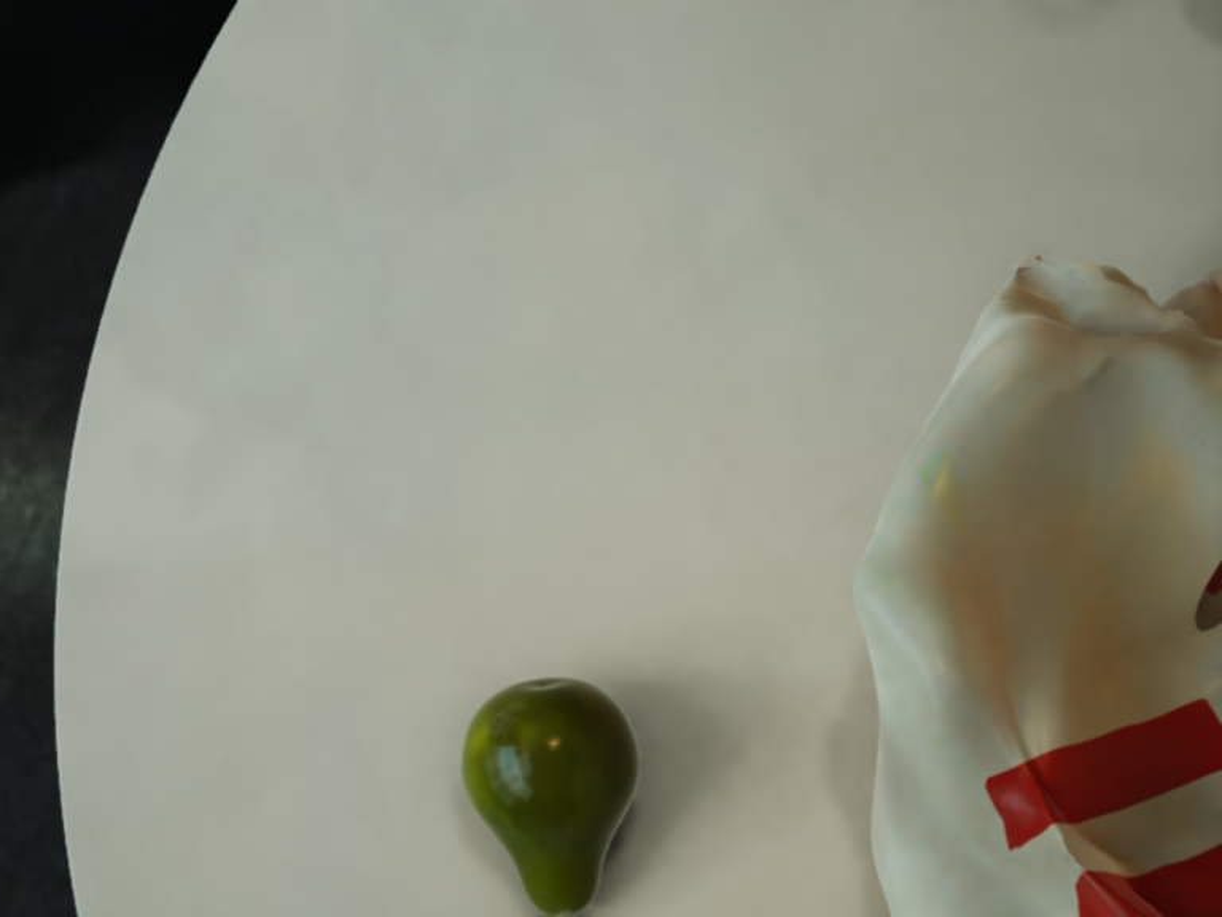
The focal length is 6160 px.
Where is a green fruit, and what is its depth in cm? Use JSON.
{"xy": [562, 776], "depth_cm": 214.7}
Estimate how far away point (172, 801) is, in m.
2.208
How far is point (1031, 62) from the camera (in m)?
2.272
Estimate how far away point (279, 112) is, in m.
2.274
